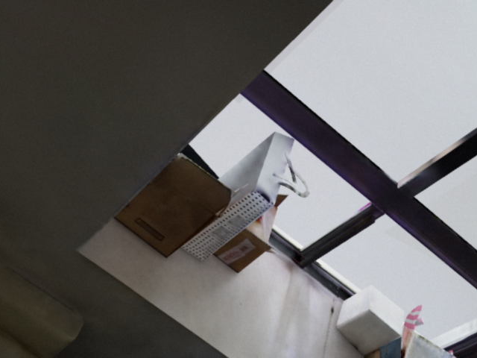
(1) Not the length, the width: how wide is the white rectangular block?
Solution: I'd put it at 0.23 m.
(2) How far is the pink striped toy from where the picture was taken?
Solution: Around 2.49 m.
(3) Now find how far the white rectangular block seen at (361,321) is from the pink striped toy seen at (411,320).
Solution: My estimate is 0.21 m.
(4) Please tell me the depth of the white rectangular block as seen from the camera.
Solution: Maybe 2.41 m.
